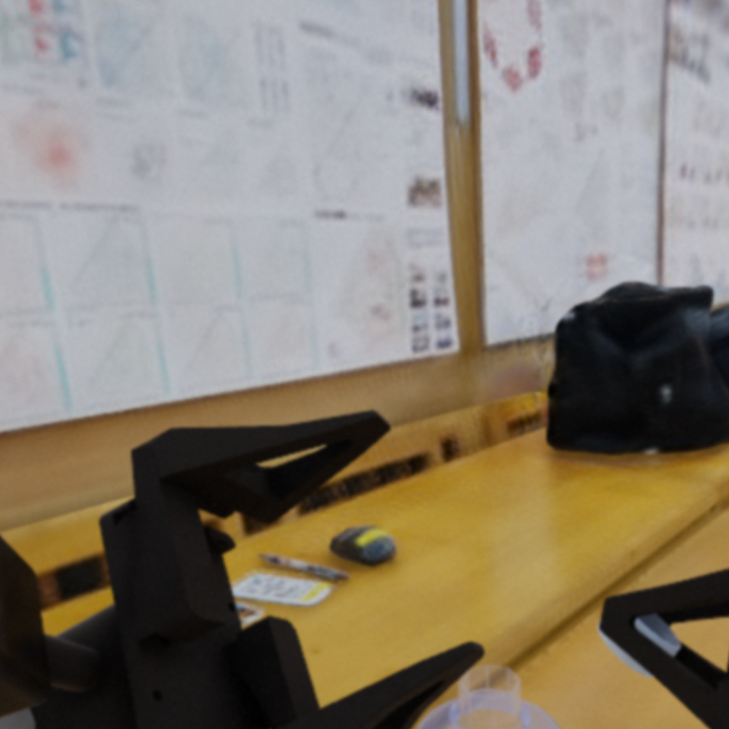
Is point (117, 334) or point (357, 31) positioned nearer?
point (117, 334)

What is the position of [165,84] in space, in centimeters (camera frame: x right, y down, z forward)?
(-23.0, -33.2, 97.9)

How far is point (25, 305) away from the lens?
2.856 feet

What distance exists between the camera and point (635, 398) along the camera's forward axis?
1.25 m

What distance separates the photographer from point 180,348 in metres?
0.99

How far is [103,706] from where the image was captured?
0.25m

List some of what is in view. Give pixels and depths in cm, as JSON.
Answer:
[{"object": "white card", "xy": [318, 586], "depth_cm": 83.9}, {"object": "black bag", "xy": [694, 364], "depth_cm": 126.5}]

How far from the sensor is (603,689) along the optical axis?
673 mm

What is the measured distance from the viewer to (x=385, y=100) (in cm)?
123.5

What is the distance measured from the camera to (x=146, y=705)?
0.764 ft

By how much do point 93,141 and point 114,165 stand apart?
0.106 ft

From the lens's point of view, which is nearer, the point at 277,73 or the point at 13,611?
the point at 13,611

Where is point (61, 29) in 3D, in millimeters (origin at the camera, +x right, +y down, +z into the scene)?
(-316, -353, 895)

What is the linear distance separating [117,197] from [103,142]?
6.0 cm

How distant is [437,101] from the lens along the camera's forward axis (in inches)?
51.95

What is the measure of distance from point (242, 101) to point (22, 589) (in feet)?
3.07

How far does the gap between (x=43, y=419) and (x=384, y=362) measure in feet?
1.76

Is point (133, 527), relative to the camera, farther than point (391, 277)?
No
